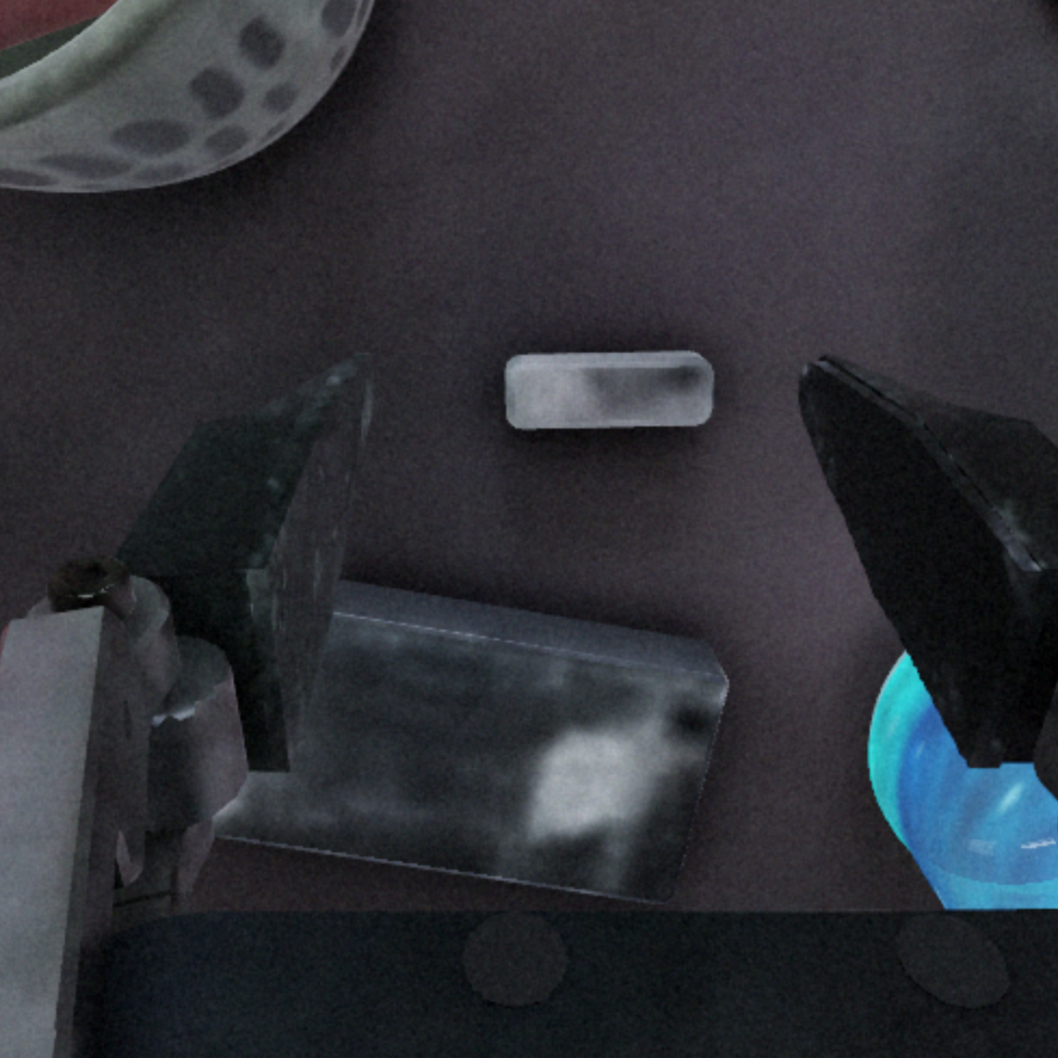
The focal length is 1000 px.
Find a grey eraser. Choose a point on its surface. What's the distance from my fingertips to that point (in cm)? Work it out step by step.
Where the fingertips would meet: pixel (587, 374), depth ~ 13.5 cm
Grey eraser: pixel (557, 392), depth ~ 19.1 cm
Ahead = object depth - fingertip depth = 19.1 - 13.5 = 5.6 cm
Right of the fingertips ~ -0.2 cm
Down from the fingertips ~ 0.0 cm
Distance = sqrt(ahead**2 + right**2 + down**2) = sqrt(5.6**2 + (-0.2)**2 + 0.0**2) = 5.6 cm
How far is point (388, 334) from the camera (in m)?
0.201
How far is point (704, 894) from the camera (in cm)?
23.0
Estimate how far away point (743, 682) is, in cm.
21.8
